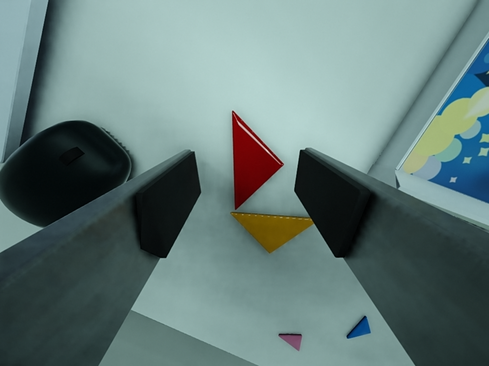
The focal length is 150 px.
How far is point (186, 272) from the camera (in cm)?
15.7
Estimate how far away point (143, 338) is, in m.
1.04
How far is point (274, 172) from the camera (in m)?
0.12
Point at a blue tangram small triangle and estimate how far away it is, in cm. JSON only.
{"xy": [360, 329], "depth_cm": 17.5}
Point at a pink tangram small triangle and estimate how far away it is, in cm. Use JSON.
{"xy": [290, 338], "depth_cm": 18.0}
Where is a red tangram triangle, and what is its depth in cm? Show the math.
Position in the image: (253, 168)
Edges: (233, 160), (279, 159)
Span in the image = sqrt((279 - 233)^2 + (160 - 159)^2) = 46 px
Physical span ≈ 3.7 cm
Depth = focal length * physical span / span in the image = 150 * 3.7 / 46 = 12.1 cm
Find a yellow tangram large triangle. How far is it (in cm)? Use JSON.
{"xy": [265, 230], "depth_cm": 13.8}
